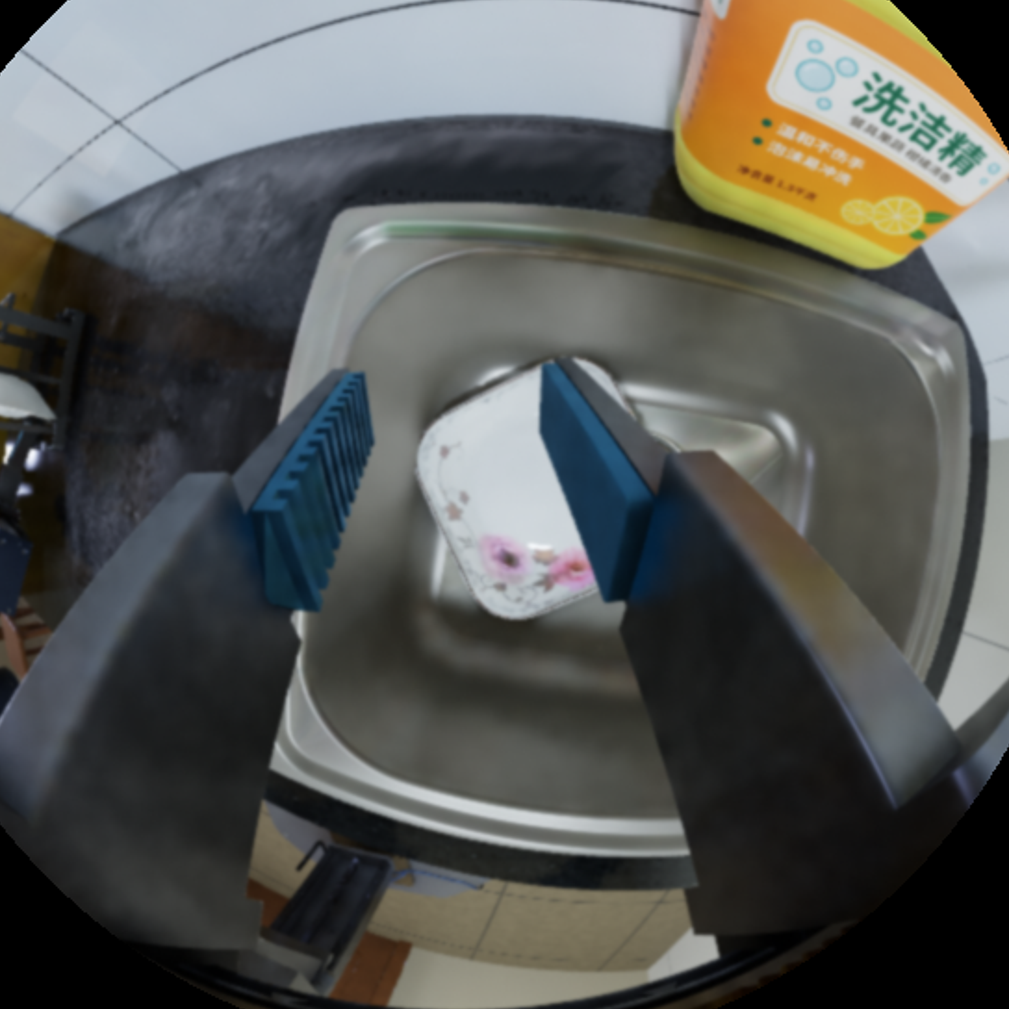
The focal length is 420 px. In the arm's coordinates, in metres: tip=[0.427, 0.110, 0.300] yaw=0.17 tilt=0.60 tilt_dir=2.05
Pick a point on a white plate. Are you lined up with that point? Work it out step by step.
White plate: pixel (12, 395)
Where the gripper would land if lowered vertically: (528, 459)
Gap right in the image ≈ -0.386 m
Gap up in the image ≈ 0.058 m
Image right, in the arm's axes = (cos(yaw), sin(yaw)) = (cos(0.17), sin(0.17)) = (0.986, 0.169)
Image up, in the arm's axes = (-sin(yaw), cos(yaw)) = (-0.169, 0.986)
Move = gap right × image right + gap up × image up = -0.386 × (0.986, 0.169) + 0.058 × (-0.169, 0.986) = (-0.390, -0.008) m
New position = tip + move = (0.427, 0.110) + (-0.390, -0.008) = (0.037, 0.102) m
Distance to move = √((-0.390)² + (-0.008)²) = 0.390 m
Lined up (within 0.02 m)? 0.390 ≥ 0.02, so no
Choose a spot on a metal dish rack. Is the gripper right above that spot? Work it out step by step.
Metal dish rack: pixel (34, 323)
Where the gripper would land if lowered vertically: (528, 459)
Gap right in the image ≈ -0.405 m
Gap up in the image ≈ 0.130 m
Image right, in the arm's axes = (cos(yaw), sin(yaw)) = (cos(0.17), sin(0.17)) = (0.986, 0.169)
Image up, in the arm's axes = (-sin(yaw), cos(yaw)) = (-0.169, 0.986)
Move = gap right × image right + gap up × image up = -0.405 × (0.986, 0.169) + 0.130 × (-0.169, 0.986) = (-0.421, 0.060) m
New position = tip + move = (0.427, 0.110) + (-0.421, 0.060) = (0.006, 0.170) m
Distance to move = √((-0.421)² + 0.060²) = 0.425 m
Lined up (within 0.02 m)? 0.425 ≥ 0.02, so no
